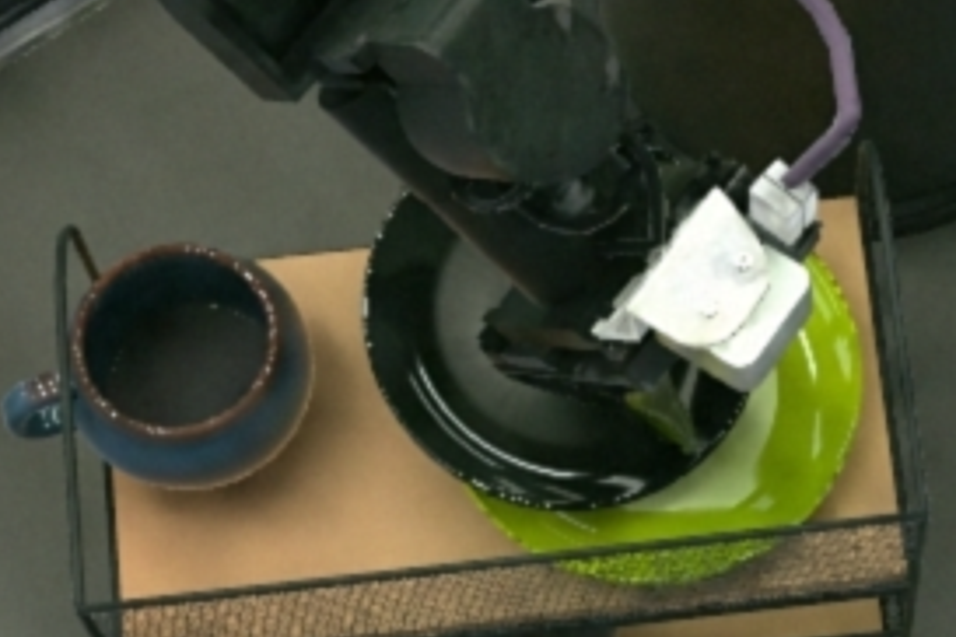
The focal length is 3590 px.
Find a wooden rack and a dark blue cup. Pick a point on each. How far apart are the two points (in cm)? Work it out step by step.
Wooden rack: at (334, 607), depth ≈ 126.3 cm
Dark blue cup: at (236, 355), depth ≈ 133.5 cm
Offset in the image plane ≈ 10.2 cm
Depth offset = 133.5 - 126.3 = 7.2 cm
Distance = sqrt(offset in the image plane^2 + depth offset^2) = sqrt(10.2^2 + 7.2^2) = 12.5 cm
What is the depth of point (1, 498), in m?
1.502
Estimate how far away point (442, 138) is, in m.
1.134
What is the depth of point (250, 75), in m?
1.169
